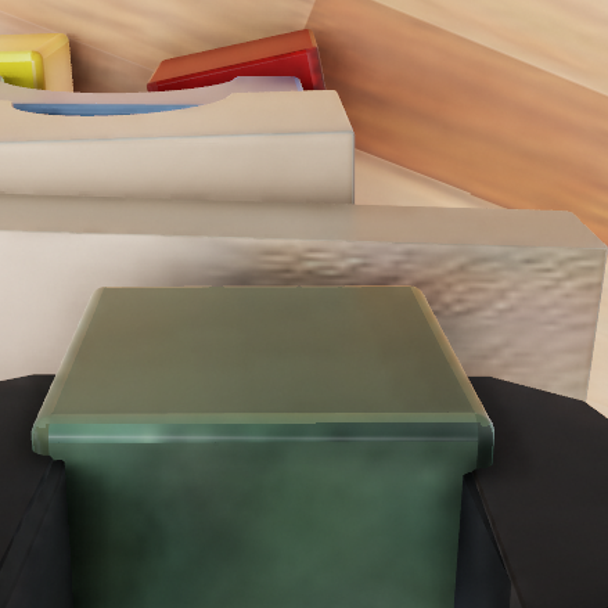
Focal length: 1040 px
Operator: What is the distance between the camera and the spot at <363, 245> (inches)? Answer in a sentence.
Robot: It's about 4.2 inches away.
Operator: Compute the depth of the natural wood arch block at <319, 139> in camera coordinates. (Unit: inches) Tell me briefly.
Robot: 4.6 inches or so.
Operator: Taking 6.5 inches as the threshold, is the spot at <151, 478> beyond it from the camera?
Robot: No.
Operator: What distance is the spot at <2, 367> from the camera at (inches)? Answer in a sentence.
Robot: The spot at <2, 367> sits about 4.3 inches away.
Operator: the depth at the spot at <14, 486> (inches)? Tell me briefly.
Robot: Roughly 2.5 inches from the viewpoint.
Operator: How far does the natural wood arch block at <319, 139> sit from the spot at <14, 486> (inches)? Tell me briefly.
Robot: About 2.6 inches apart.
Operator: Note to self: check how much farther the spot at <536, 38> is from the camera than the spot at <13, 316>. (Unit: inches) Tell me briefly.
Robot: Around 3.7 inches deeper.
